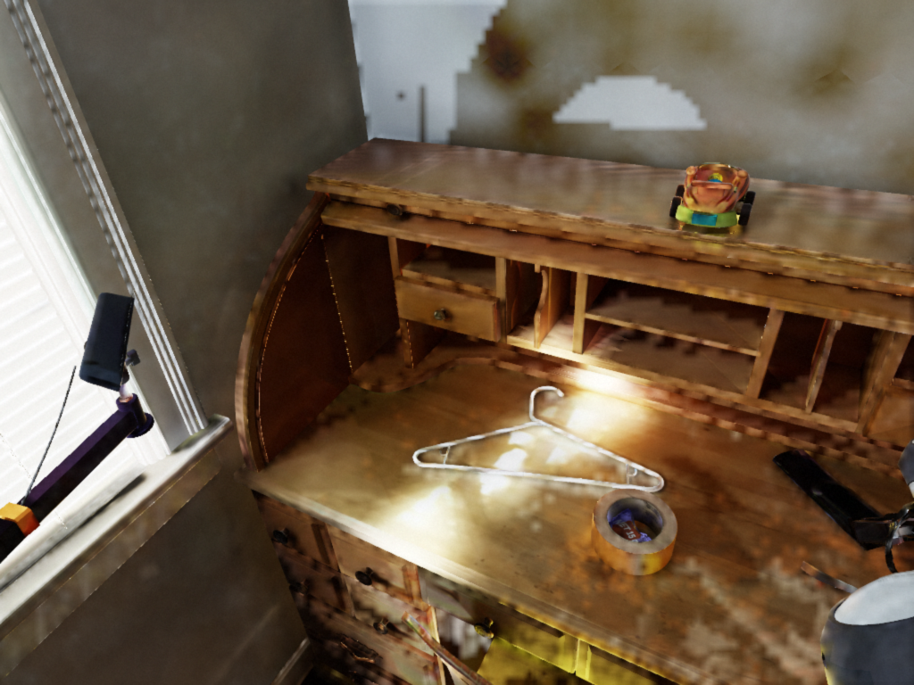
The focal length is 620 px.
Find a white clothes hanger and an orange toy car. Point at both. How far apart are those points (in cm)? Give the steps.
White clothes hanger: at (611, 454), depth ~ 105.6 cm
Orange toy car: at (716, 193), depth ~ 77.0 cm
Difference in the image plane ~ 37.9 cm
Depth difference = 105.6 - 77.0 = 28.6 cm
Total distance = sqrt(difference in the image plane**2 + depth difference**2) = sqrt(37.9**2 + 28.6**2) = 47.5 cm
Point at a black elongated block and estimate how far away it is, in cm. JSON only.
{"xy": [840, 495], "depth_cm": 94.1}
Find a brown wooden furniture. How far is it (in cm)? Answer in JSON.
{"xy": [826, 298], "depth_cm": 74.8}
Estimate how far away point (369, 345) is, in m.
1.297
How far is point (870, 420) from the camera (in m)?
0.842
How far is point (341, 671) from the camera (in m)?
1.396
